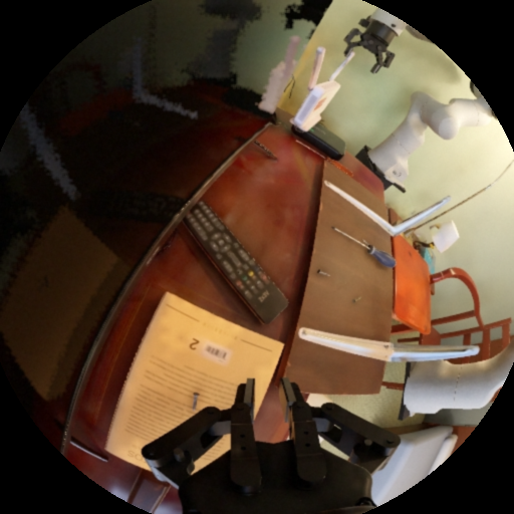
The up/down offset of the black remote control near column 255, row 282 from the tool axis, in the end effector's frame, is 0.084 m up.
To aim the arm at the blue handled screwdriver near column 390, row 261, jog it 0.276 m right and 0.115 m up.
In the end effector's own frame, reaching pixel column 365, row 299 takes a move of 0.196 m right, 0.042 m up and 0.181 m forward.
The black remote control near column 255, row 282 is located 0.150 m from the end effector's fingertips.
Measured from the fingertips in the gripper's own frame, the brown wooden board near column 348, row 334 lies 0.145 m right, 0.010 m down and 0.147 m forward.
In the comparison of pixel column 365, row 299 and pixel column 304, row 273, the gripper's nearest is pixel column 304, row 273.
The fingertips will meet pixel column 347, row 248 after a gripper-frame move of 0.167 m right, 0.141 m up and 0.201 m forward.
